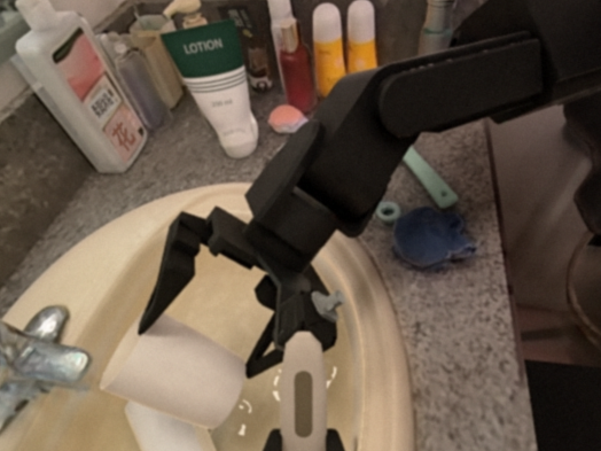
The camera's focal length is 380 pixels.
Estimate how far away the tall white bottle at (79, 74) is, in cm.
51.9
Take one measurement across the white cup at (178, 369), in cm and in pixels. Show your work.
True span ≈ 10.9 cm
Edges: (118, 345), (239, 393)
Apparent span = √((239 - 118)² + (393 - 345)²) = 130 px
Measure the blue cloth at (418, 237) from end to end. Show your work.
True span ≈ 8.4 cm
Edges: (394, 243), (462, 227)
Apparent span = √((462 - 394)² + (243 - 227)²) = 70 px
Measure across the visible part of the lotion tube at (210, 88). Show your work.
True span ≈ 16.8 cm
Edges: (197, 26), (222, 142)
Apparent span = √((222 - 197)² + (142 - 26)²) = 119 px
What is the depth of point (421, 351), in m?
0.364
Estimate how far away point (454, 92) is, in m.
0.265
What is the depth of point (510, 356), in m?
0.353
